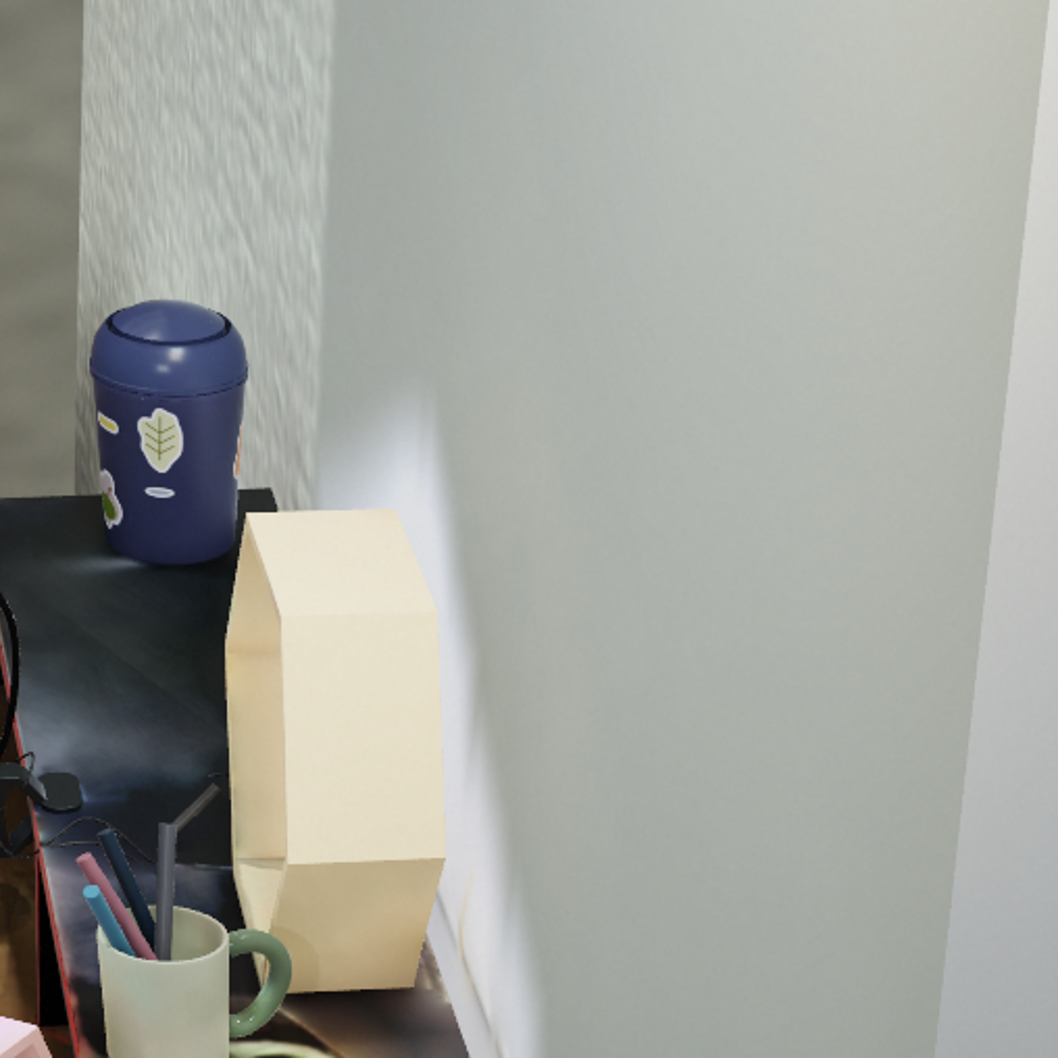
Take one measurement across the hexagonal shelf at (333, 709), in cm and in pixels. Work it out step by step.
Physical size ≈ 31.3 cm
Edges: (326, 510), (344, 989)
Size in the image = √((344 − 326)² + (989 − 510)²) = 479 px
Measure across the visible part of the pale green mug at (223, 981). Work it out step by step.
Physical size ≈ 12.1 cm
Edges: (102, 981), (291, 981)
Size in the image = 291 − 102 = 189 px
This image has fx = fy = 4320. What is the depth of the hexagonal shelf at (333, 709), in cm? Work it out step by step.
Depth = focal length × physical size / size in the image = 4320 × 31.3 / 479 = 282.3 cm
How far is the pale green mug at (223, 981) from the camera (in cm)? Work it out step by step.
Depth = focal length × physical size / size in the image = 4320 × 12.1 / 189 = 276.6 cm
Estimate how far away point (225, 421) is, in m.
3.397
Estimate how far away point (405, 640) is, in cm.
271.6
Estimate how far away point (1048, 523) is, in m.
1.692
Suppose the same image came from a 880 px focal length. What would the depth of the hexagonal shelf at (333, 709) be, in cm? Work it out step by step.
Depth = focal length × physical size / size in the image = 880 × 31.3 / 479 = 57.5 cm
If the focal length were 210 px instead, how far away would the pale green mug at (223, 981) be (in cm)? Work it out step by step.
Depth = focal length × physical size / size in the image = 210 × 12.1 / 189 = 13.4 cm
